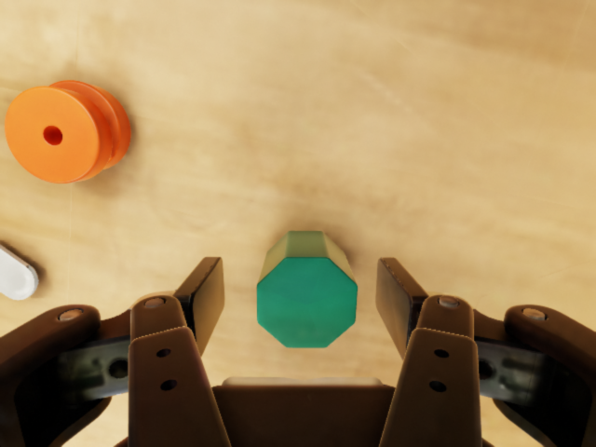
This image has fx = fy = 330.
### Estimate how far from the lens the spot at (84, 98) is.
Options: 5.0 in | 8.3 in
5.0 in

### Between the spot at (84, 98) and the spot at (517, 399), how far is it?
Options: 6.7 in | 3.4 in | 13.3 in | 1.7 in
6.7 in

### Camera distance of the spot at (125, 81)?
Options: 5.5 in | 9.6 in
5.5 in

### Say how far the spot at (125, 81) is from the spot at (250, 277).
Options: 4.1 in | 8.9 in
4.1 in

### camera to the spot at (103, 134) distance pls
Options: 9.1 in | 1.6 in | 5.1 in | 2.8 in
5.1 in

